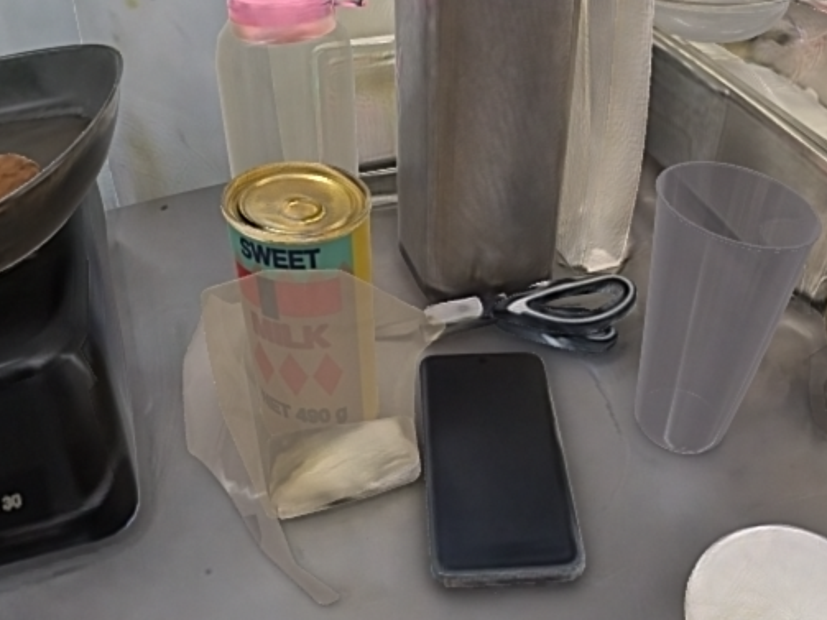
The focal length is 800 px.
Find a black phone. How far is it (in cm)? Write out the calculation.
Location: (471, 458)
Edge pixels: (425, 472), (567, 463)
Span in the image = sqrt((567 - 425)^2 + (472 - 463)^2) = 142 px
Real span ≈ 7.6 cm
Depth = focal length * real span / span in the image = 800 * 7.6 / 142 = 42.8 cm
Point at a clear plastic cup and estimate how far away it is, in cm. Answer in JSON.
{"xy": [716, 337], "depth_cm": 37.7}
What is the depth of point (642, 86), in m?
0.453
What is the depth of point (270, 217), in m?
0.363
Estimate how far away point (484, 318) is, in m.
0.519
